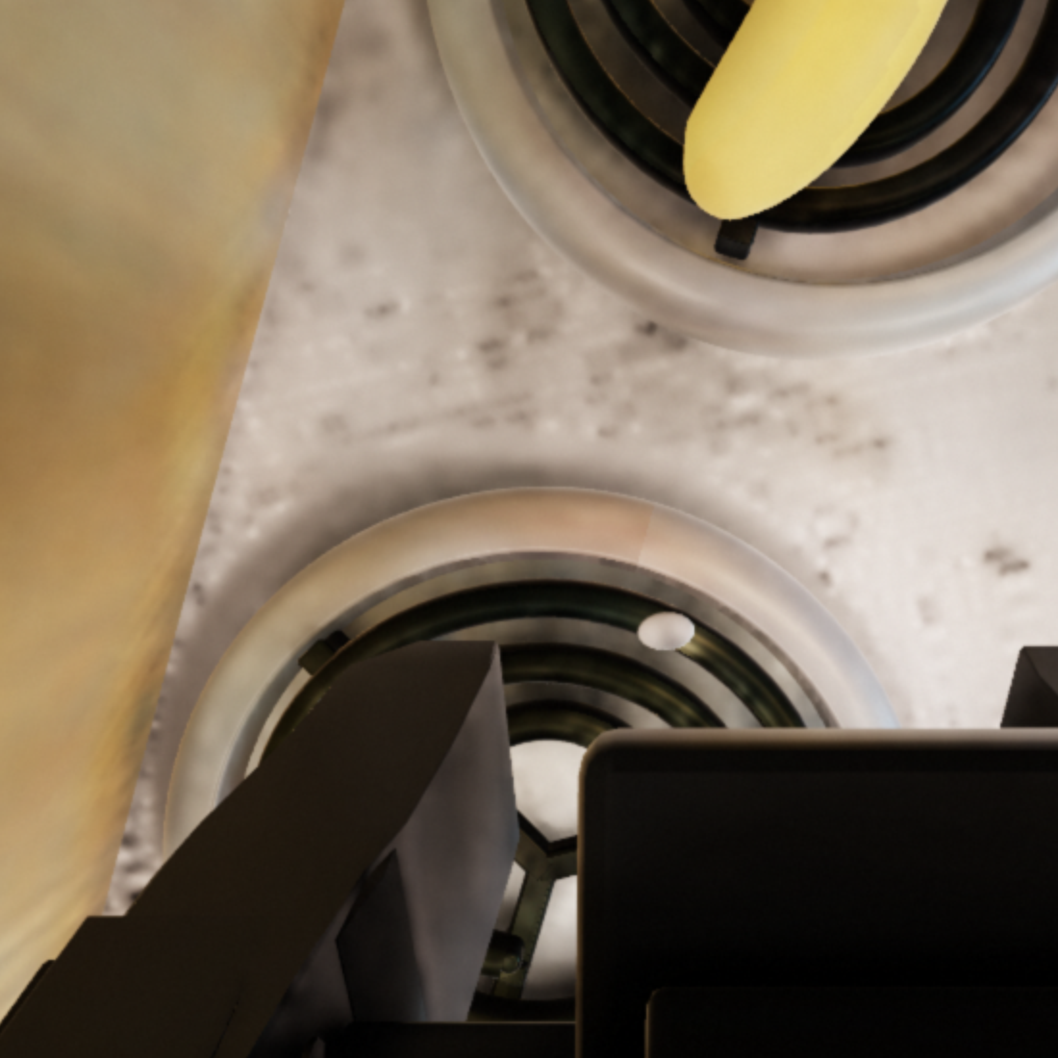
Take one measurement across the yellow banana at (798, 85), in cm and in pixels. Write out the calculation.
Real size ≈ 2.1 cm
Endpoints: (729, 46), (867, 124)
Apparent size = √((867 - 729)² + (124 - 46)²) = 159 px
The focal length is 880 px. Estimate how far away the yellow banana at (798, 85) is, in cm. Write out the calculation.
Distance = focal length × real size / apparent size = 880 × 2.1 / 159 = 11.6 cm
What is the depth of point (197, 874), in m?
0.05
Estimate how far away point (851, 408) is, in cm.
15.9
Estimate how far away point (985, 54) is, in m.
0.14
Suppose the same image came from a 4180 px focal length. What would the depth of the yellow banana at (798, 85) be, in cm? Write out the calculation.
Distance = focal length × real size / apparent size = 4180 × 2.1 / 159 = 55.2 cm
